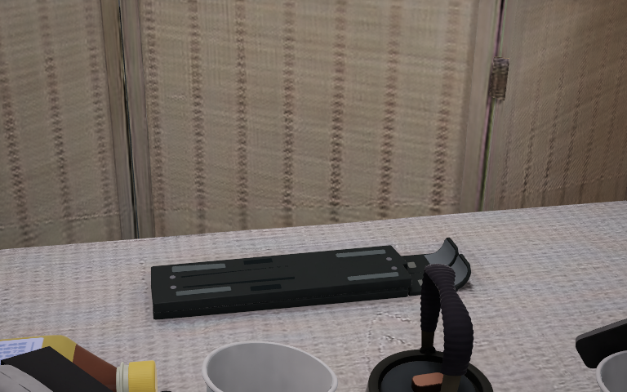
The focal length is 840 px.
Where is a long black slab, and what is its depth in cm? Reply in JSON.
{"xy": [210, 279], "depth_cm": 71.2}
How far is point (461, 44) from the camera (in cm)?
92.3
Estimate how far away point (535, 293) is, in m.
0.73
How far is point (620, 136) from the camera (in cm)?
128.5
